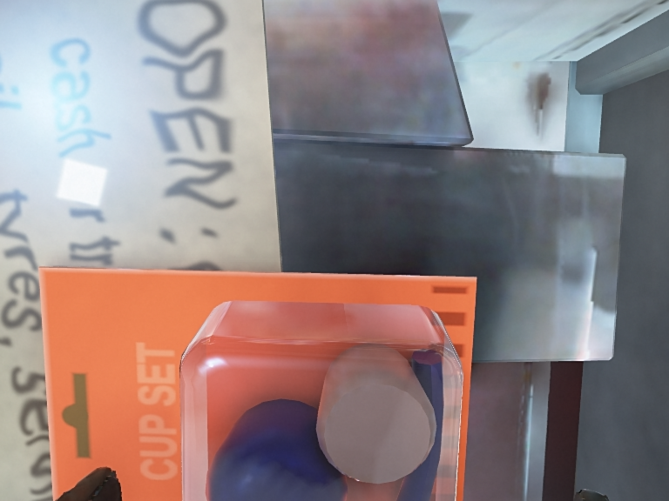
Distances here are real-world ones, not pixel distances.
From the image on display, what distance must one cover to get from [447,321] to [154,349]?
0.082m

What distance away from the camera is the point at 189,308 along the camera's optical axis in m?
0.124

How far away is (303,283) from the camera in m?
0.122

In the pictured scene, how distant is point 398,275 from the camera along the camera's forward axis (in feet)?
0.402

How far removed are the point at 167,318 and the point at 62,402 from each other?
4.0 cm

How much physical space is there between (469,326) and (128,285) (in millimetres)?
94

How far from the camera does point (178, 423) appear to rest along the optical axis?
0.128m

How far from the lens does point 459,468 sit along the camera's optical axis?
12.9cm

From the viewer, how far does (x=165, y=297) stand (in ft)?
0.405

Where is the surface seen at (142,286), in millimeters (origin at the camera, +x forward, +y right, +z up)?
(123, -53, -10)

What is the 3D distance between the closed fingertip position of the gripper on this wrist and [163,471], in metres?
0.065

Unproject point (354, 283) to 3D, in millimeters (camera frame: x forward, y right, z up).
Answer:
(122, 5, -9)

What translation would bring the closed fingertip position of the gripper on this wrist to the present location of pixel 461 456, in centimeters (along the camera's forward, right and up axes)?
(3.6, 3.5, -0.8)

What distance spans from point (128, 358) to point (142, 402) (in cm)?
1.3

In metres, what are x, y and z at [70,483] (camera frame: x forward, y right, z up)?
(0.131, -0.077, -0.068)

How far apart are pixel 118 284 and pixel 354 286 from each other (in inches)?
2.56

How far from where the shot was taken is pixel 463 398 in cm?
12.6

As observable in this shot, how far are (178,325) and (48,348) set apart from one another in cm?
3.8

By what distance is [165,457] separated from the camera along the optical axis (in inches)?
5.10

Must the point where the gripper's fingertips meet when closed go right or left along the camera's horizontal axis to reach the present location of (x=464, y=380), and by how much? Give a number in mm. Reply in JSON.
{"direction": "right", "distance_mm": 35}

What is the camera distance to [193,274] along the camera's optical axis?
0.123 metres
